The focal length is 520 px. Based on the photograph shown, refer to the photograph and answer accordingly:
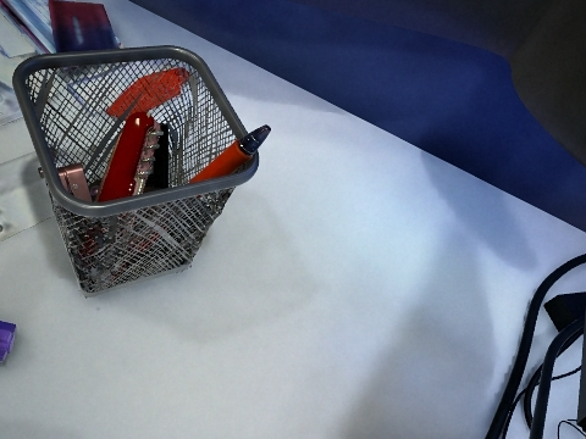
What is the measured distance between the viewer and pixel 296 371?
0.32 m

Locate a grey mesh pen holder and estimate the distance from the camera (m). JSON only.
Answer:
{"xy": [28, 67], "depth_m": 0.244}

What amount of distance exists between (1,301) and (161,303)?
87mm

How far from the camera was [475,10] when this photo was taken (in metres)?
0.36

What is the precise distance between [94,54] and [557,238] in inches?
16.17

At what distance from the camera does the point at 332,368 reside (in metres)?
0.33

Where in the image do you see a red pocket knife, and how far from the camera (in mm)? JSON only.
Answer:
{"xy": [142, 145], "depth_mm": 293}

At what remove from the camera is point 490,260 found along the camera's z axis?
428 mm

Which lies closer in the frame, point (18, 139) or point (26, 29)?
point (18, 139)

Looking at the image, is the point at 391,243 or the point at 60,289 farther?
the point at 391,243

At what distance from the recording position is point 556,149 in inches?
17.99

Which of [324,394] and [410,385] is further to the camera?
[410,385]

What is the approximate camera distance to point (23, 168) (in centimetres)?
33.8

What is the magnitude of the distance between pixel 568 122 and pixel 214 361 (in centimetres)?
26.2

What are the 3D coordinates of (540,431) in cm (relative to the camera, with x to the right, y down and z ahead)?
(12.8, 11.0, 27.3)

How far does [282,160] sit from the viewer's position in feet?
1.38

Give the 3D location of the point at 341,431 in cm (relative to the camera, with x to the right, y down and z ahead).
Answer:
(2.8, 12.3, 30.4)

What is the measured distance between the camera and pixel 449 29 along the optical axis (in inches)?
14.58

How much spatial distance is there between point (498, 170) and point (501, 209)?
4.1 centimetres

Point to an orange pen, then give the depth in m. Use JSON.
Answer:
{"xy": [233, 157], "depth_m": 0.249}
